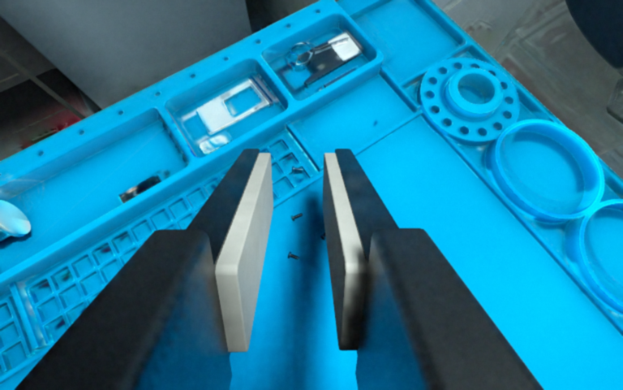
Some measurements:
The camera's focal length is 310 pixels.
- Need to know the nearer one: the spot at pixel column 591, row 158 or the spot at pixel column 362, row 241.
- the spot at pixel column 362, row 241
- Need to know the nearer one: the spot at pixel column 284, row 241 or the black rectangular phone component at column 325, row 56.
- the spot at pixel column 284, row 241
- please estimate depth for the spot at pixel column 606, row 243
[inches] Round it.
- 4 inches
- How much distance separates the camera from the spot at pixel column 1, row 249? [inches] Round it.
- 4 inches
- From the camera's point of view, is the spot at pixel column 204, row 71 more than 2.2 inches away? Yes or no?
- yes
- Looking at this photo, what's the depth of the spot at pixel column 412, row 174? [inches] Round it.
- 5 inches
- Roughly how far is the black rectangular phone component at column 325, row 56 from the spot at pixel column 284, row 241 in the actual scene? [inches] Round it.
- 3 inches
